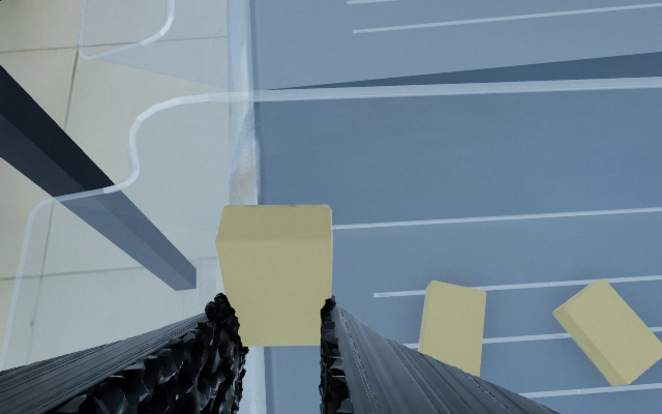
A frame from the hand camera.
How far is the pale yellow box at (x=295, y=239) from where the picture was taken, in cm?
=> 8.3 cm
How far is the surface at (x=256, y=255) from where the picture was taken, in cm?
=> 8.4 cm
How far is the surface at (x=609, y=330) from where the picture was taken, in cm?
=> 17.0 cm
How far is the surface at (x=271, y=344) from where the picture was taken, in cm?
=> 10.1 cm
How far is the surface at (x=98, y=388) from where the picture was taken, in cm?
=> 4.5 cm
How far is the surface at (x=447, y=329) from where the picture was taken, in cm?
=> 17.1 cm
